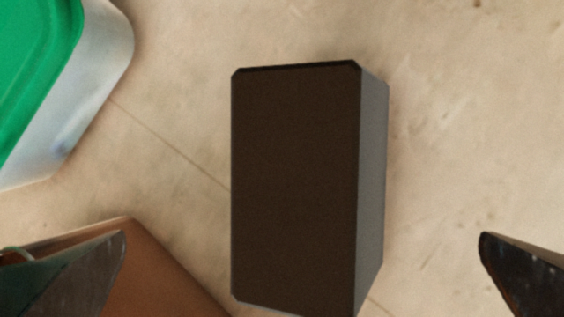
Q: From this vantage point, how far off is the green lidded tub at pixel (73, 99), in centimeters?
A: 25.8
Q: Range to the point at (192, 101), in centimeters?
A: 27.7
Q: depth from camera for the point at (525, 286)
(in centimeters)
A: 10.1
Q: Along the viewing direction, how far away is the point at (558, 54), in centimeters?
A: 21.7
Q: What distance separates the point at (558, 54) from the green lidded tub at pixel (73, 99), in centimeters?
A: 23.4
Q: Figure out whether the point at (3, 112) or the point at (513, 253) is nearer the camera.
A: point at (513, 253)
Q: What distance separates the point at (513, 253) from the point at (62, 269), in centimeters?
A: 9.1
Q: distance camera the point at (62, 269)
(in centimeters)
A: 8.7
